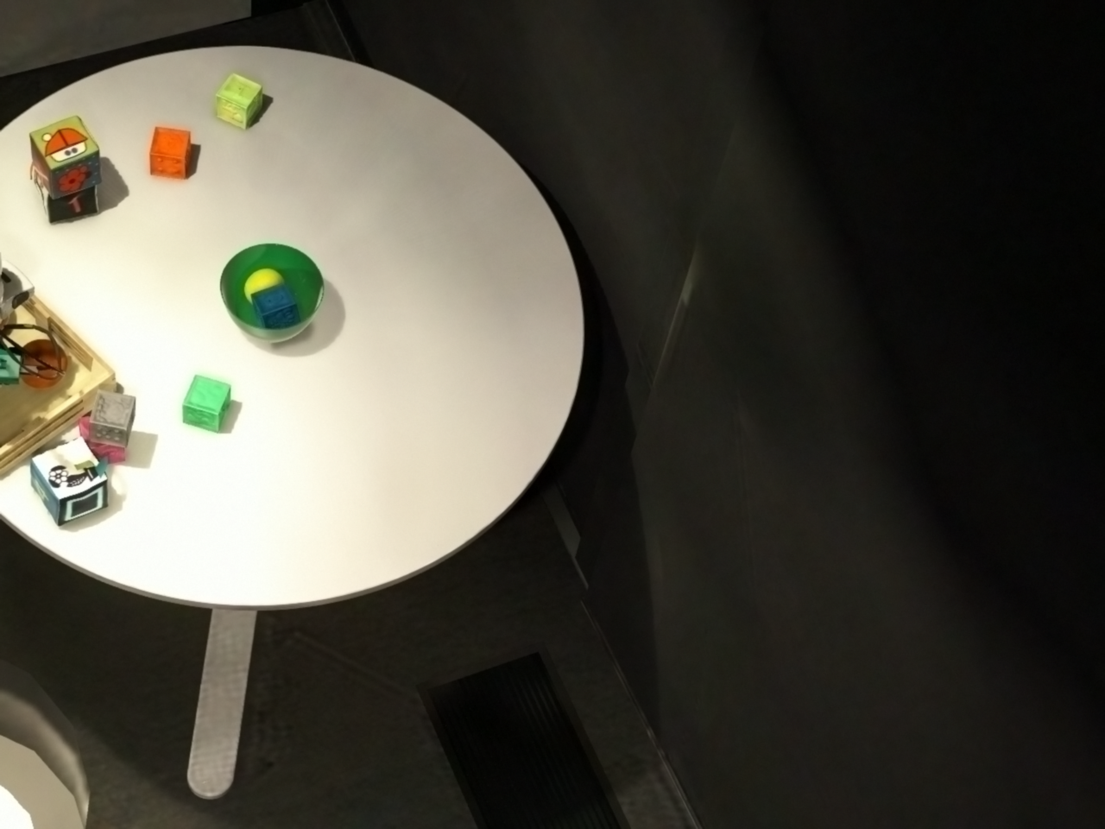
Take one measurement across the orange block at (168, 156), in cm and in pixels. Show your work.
True span: about 7.5 cm
Endpoints: (166, 176), (173, 128)
Span in pixels = sqrt((173 - 166)^2 + (176 - 128)^2) = 49 px
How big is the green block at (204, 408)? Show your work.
True span: about 7.4 cm
Endpoints: (199, 427), (213, 379)
Span in pixels = sqrt((213 - 199)^2 + (427 - 379)^2) = 50 px
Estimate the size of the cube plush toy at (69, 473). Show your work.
True span: about 10.5 cm
Endpoints: (58, 445), (87, 514)
Span in pixels = sqrt((87 - 58)^2 + (514 - 445)^2) = 75 px
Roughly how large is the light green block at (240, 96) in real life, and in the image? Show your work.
True span: about 7.5 cm
Endpoints: (229, 122), (248, 79)
Span in pixels = sqrt((248 - 229)^2 + (122 - 79)^2) = 47 px
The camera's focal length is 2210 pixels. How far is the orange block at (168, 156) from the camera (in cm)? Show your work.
Distance = focal length * true span / span in pixels = 2210 * 7.5 / 49 = 338.3 cm
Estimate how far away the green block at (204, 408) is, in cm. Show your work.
Distance = focal length * true span / span in pixels = 2210 * 7.4 / 50 = 327.1 cm
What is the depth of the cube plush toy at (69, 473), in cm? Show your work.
Distance = focal length * true span / span in pixels = 2210 * 10.5 / 75 = 309.4 cm
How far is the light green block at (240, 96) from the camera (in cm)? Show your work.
Distance = focal length * true span / span in pixels = 2210 * 7.5 / 47 = 352.7 cm
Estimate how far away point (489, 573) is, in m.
3.958
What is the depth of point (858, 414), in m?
2.723
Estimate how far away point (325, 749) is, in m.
3.747
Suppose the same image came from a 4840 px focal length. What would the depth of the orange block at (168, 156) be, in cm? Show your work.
Distance = focal length * true span / span in pixels = 4840 * 7.5 / 49 = 740.8 cm
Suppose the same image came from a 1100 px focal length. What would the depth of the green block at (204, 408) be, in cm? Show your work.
Distance = focal length * true span / span in pixels = 1100 * 7.4 / 50 = 162.8 cm
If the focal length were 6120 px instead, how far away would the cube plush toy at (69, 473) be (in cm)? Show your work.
Distance = focal length * true span / span in pixels = 6120 * 10.5 / 75 = 856.8 cm
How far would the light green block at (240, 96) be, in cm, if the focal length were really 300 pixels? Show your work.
Distance = focal length * true span / span in pixels = 300 * 7.5 / 47 = 47.9 cm
